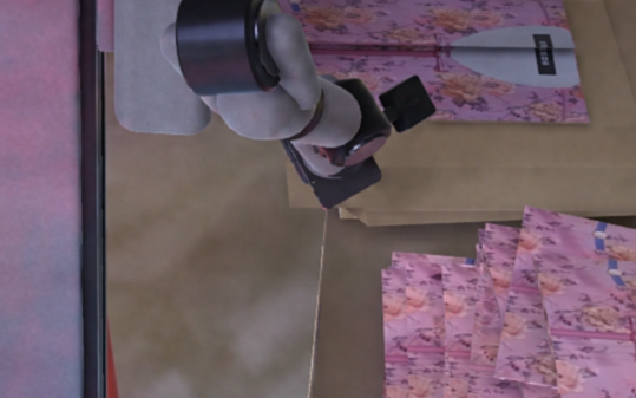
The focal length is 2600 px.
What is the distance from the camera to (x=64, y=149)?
253.5cm

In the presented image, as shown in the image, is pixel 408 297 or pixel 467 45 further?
pixel 467 45

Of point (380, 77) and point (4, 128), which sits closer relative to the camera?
point (4, 128)

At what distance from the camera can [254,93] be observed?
2.08 metres

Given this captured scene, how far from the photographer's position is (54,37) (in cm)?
246.9

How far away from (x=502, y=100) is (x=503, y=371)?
0.56m

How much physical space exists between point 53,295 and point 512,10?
0.66 metres

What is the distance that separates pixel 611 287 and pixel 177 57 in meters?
0.53

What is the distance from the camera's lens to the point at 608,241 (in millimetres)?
2463

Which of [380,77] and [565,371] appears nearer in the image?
[565,371]

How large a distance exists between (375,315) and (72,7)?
0.41 m

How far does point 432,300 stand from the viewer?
2.44 metres

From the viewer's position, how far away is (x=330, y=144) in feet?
7.40

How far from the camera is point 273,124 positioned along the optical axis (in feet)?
6.86

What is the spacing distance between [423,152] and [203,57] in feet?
2.25

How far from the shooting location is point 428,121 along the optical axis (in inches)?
107.40

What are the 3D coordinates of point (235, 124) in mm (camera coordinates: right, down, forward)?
(-67, -60, 2096)

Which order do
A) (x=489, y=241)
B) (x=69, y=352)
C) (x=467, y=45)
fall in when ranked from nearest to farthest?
(x=489, y=241)
(x=69, y=352)
(x=467, y=45)

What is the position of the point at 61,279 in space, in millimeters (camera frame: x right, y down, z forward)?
(-258, 81, 2618)

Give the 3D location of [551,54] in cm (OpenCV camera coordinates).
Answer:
(25.6, -15.8, 284.7)

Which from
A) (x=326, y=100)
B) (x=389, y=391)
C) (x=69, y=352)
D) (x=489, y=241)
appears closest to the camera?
(x=326, y=100)

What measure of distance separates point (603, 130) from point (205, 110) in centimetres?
48.0

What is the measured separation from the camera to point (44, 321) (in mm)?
2647
